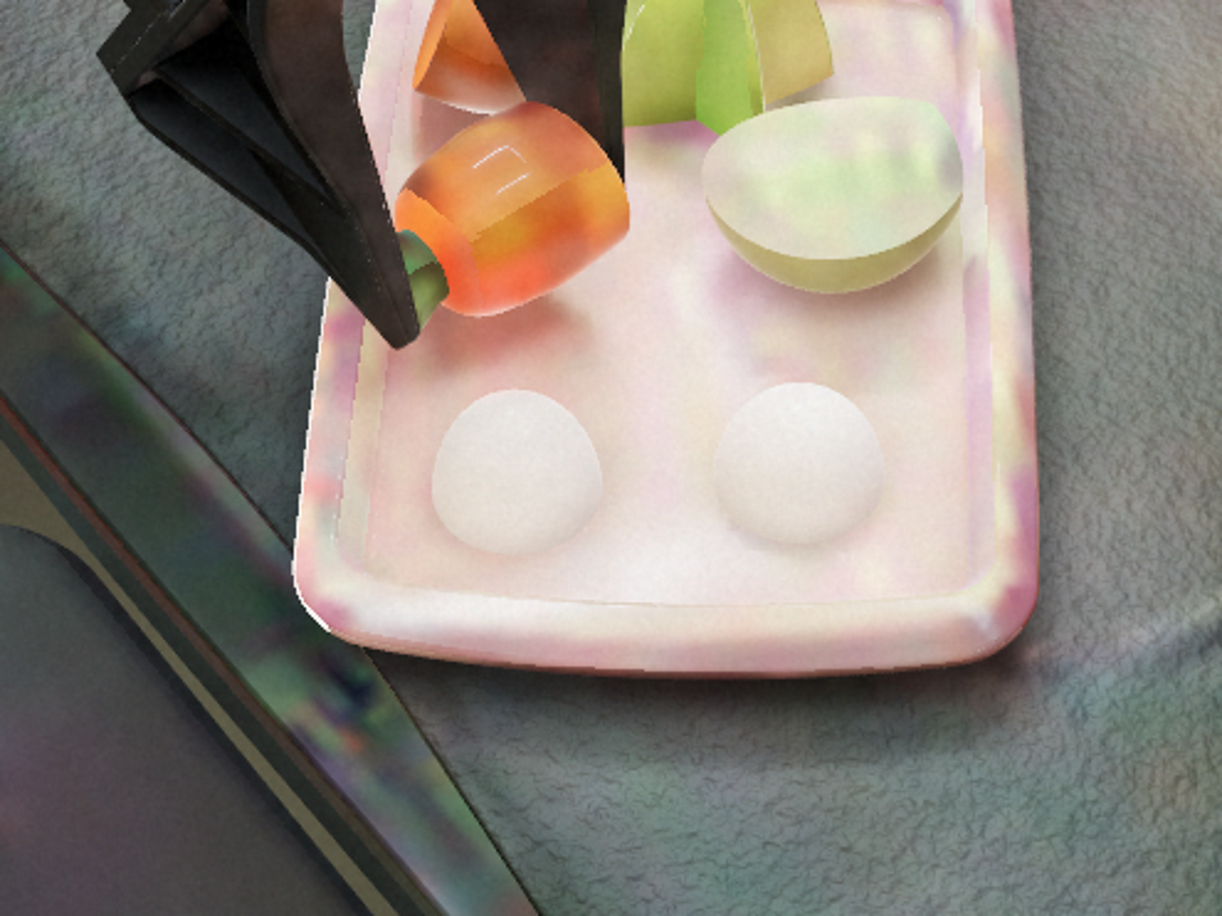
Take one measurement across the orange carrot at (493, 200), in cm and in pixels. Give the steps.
Physical span ≈ 3.8 cm
Edges: (459, 132), (541, 296)
Apparent span = √((541 - 459)² + (296 - 132)²) = 183 px
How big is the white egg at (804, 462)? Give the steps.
Physical span ≈ 3.5 cm
Edges: (713, 462), (883, 462)
Apparent span = 883 - 713 = 170 px
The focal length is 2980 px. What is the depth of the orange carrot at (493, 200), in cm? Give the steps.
Distance = focal length · physical span / apparent span = 2980 · 3.8 / 183 = 61.9 cm
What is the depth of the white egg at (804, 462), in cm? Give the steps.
Distance = focal length · physical span / apparent span = 2980 · 3.5 / 170 = 61.4 cm
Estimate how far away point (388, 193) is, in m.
0.68
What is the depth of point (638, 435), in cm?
63.4
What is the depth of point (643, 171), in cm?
68.5
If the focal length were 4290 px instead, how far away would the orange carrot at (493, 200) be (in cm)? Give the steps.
Distance = focal length · physical span / apparent span = 4290 · 3.8 / 183 = 89.1 cm
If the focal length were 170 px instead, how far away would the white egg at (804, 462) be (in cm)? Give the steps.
Distance = focal length · physical span / apparent span = 170 · 3.5 / 170 = 3.5 cm
